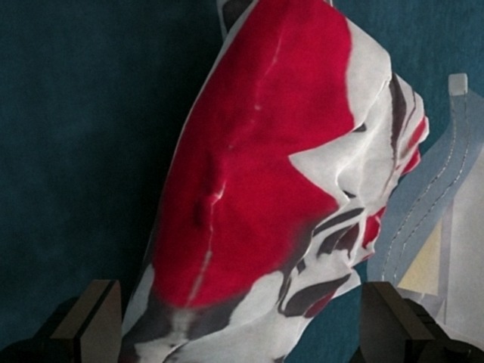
L/R of point x=57, y=275 w.r.t. gripper:
Left
shift to point the jaws at point x=347, y=114:
3.8 centimetres to the right, 5.5 centimetres up
horizontal and vertical fingertip correction for point x=457, y=76:
11.8 centimetres to the right, 7.0 centimetres up
approach-axis distance from the fingertips to point x=457, y=76:
13.9 centimetres
